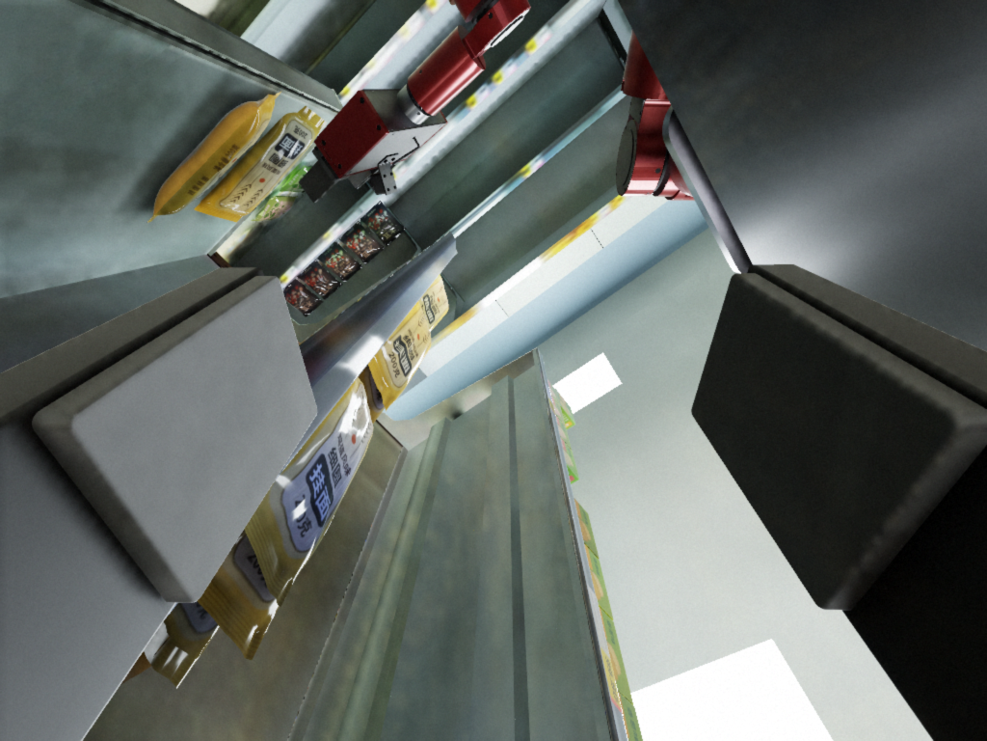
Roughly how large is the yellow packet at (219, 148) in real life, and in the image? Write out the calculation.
Physical size: about 22.9 cm
Edges: (147, 221), (273, 95)
Apparent size = sqrt((273 - 147)^2 + (221 - 95)^2) = 178 px
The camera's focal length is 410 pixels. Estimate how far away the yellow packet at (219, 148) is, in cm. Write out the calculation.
Depth = focal length * physical size / apparent size = 410 * 22.9 / 178 = 52.7 cm
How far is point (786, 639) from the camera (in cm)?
128.9
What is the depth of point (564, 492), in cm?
45.8
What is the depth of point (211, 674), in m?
0.441
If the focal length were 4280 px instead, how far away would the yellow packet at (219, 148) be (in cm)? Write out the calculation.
Depth = focal length * physical size / apparent size = 4280 * 22.9 / 178 = 550.6 cm
